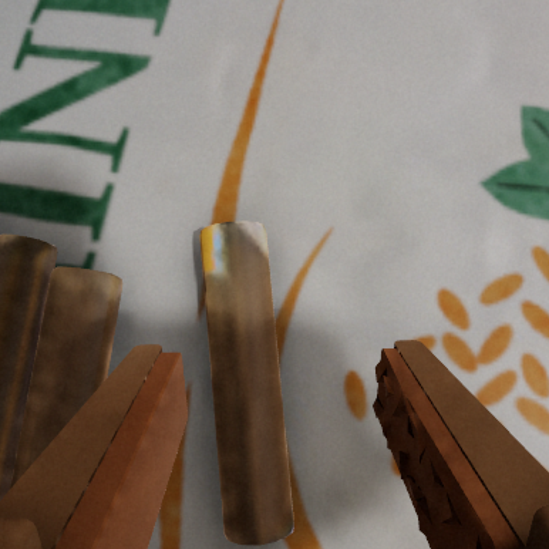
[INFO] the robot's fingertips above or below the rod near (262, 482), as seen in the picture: above
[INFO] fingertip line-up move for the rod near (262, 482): left: 4 millimetres, down: 38 millimetres
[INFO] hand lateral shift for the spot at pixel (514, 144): right: 63 millimetres
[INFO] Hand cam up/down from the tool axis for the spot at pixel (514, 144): up
